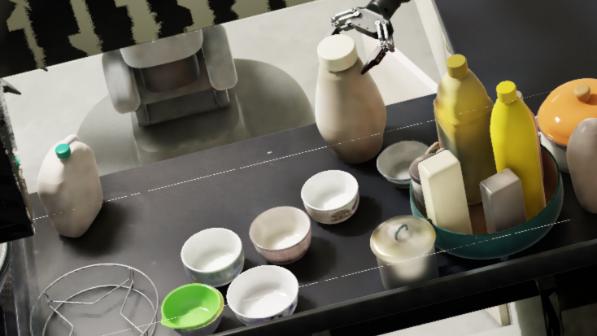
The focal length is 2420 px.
> Where along the depth axis is point [39, 115], counting from the camera (m)?
6.03
> If you measured straight from the lidded cylindrical container @ [407, 237] to the bottle @ [337, 121] with a ruler, what would you get (m)?
0.34
> Going by depth from the camera, is point [62, 44] the nearer one relative to the bottle @ [337, 121]? Yes or no?
yes
